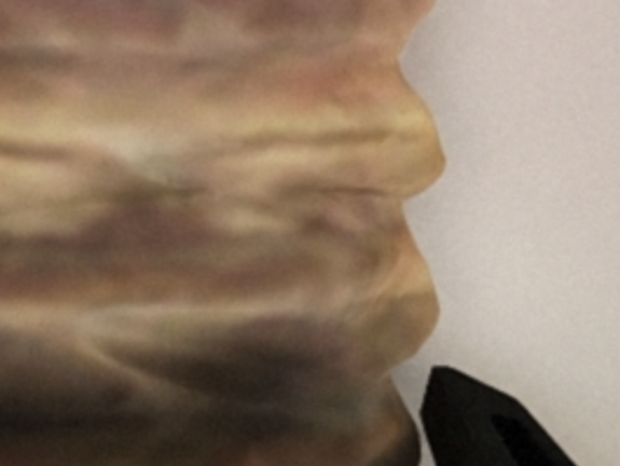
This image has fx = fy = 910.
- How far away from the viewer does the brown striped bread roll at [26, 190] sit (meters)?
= 0.084
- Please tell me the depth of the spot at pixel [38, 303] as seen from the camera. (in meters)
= 0.084
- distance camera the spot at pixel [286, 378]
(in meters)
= 0.098
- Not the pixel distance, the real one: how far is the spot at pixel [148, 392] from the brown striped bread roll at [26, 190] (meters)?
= 0.023
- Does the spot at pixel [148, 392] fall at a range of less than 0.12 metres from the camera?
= yes
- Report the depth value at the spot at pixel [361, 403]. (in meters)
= 0.103
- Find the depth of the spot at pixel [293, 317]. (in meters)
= 0.092
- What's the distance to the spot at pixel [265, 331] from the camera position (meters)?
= 0.092
